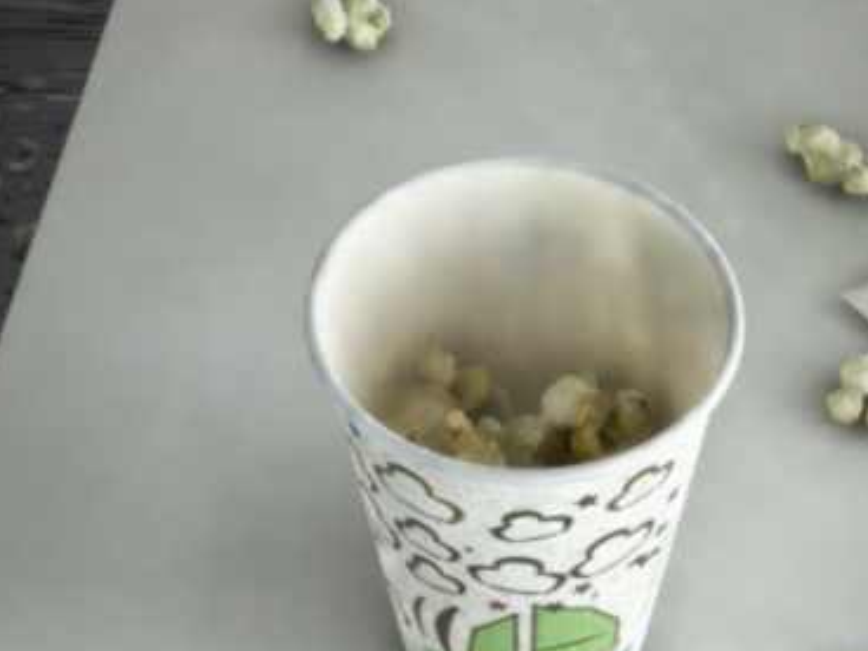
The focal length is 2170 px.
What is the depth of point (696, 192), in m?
0.629
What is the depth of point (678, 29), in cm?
67.3
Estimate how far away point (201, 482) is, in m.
0.553
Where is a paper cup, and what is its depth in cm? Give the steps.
Position in the image: (571, 560)
Edge pixels: (360, 490), (738, 365)
Span in pixels = √((738 - 360)² + (490 - 365)²) = 398 px
Real span ≈ 8.4 cm
Depth = focal length · real span / span in pixels = 2170 · 8.4 / 398 = 45.8 cm
